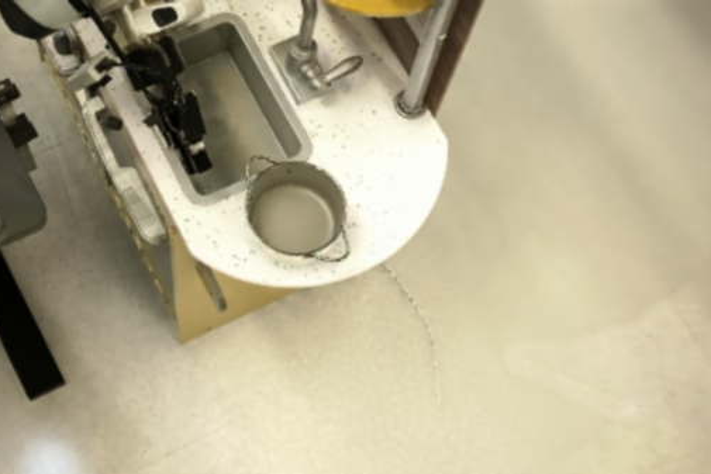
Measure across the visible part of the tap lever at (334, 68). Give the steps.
Actual size ≈ 7.0 cm
Edges: (310, 84), (354, 56)
Size in the image = √((354 − 310)² + (84 − 56)²) = 52 px
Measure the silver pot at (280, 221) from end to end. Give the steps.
Actual size ≈ 13.2 cm
Edges: (244, 209), (347, 209)
Size in the image = 347 − 244 = 103 px
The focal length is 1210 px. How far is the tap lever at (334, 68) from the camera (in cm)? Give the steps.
Distance = focal length × actual size / size in the image = 1210 × 7.0 / 52 = 162.9 cm
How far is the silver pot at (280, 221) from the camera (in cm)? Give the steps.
Distance = focal length × actual size / size in the image = 1210 × 13.2 / 103 = 155.1 cm
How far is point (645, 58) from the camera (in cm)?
235.6
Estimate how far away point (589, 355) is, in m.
2.15
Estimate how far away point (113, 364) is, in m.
2.10
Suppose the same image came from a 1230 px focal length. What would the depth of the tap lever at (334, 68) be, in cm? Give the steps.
Distance = focal length × actual size / size in the image = 1230 × 7.0 / 52 = 165.6 cm
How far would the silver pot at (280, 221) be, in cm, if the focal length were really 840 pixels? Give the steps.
Distance = focal length × actual size / size in the image = 840 × 13.2 / 103 = 107.7 cm
